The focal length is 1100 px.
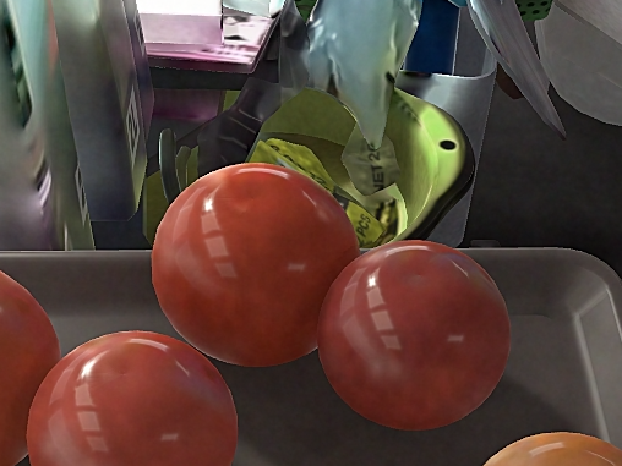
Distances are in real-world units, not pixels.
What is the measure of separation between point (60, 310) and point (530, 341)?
117 mm

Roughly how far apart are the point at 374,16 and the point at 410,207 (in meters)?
0.142

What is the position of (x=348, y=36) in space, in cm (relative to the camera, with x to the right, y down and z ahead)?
(2.8, -14.3, 81.5)

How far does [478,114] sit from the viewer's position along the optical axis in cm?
87.6

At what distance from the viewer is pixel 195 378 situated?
0.714 feet

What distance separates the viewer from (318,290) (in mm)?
245

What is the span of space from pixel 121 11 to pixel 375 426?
1.386 ft

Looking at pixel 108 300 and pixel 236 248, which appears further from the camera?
pixel 108 300

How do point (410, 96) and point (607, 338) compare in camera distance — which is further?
point (410, 96)

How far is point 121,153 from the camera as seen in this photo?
24.88 inches

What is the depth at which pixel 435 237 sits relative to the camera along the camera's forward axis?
97.5 cm

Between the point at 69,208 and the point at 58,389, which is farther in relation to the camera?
the point at 69,208

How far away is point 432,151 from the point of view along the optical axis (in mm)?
792

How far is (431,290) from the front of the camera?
0.230m

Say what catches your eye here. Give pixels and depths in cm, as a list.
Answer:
- tomato (414, 323): 22.6 cm

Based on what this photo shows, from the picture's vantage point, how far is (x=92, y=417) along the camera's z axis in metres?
0.209

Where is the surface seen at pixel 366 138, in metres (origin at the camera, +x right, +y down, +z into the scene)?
(0.041, -0.068, 0.798)

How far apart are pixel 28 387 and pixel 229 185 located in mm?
62
